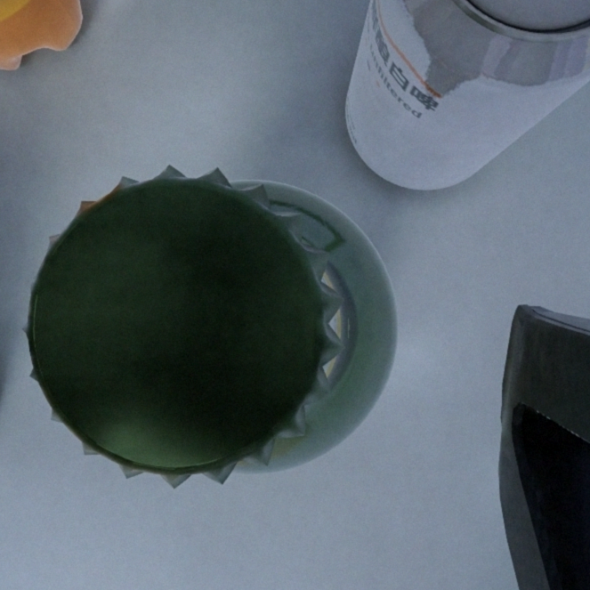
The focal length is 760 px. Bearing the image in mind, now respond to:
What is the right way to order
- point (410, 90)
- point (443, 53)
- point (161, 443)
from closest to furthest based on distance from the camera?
point (161, 443)
point (443, 53)
point (410, 90)

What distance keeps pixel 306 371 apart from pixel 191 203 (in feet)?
0.060

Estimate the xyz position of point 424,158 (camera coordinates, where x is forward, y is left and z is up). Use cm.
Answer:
(26.6, -4.5, 4.7)

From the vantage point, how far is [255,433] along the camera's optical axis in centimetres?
6.8

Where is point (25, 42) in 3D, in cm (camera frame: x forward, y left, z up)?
(29.3, 10.3, 9.7)

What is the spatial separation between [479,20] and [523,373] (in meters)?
0.115

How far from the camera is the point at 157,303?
6.8 centimetres

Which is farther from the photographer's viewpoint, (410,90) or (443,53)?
(410,90)

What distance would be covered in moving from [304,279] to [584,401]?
2.5 cm

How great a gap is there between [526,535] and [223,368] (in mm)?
34

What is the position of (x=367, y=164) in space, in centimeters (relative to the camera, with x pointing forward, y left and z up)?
(31.9, -3.0, 5.4)

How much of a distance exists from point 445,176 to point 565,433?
8.78 inches

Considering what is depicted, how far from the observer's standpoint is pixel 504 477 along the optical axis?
0.081 metres

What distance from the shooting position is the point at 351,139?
319 millimetres

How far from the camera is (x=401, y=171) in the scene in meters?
0.295

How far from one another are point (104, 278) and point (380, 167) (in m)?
0.251

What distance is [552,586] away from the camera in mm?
68

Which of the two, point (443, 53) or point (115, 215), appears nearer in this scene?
point (115, 215)

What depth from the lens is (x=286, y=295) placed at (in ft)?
0.223

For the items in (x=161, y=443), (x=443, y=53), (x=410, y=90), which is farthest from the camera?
(x=410, y=90)

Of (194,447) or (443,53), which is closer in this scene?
(194,447)

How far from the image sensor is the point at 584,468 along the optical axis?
0.076 metres

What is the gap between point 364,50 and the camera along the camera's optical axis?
0.791 ft
